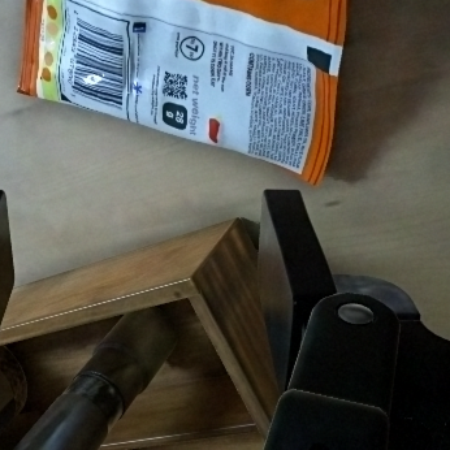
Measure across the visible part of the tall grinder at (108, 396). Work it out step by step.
Physical span ≈ 2.5 cm
Edges: (78, 372), (126, 410)
Apparent span = √((126 - 78)² + (410 - 372)²) = 61 px
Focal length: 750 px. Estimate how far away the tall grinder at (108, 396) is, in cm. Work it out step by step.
Distance from the camera = focal length · physical span / apparent span = 750 · 2.5 / 61 = 30.7 cm
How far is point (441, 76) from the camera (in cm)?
26.0
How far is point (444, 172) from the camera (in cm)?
27.3
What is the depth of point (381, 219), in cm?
29.0
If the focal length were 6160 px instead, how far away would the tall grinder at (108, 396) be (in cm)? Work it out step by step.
Distance from the camera = focal length · physical span / apparent span = 6160 · 2.5 / 61 = 252.5 cm
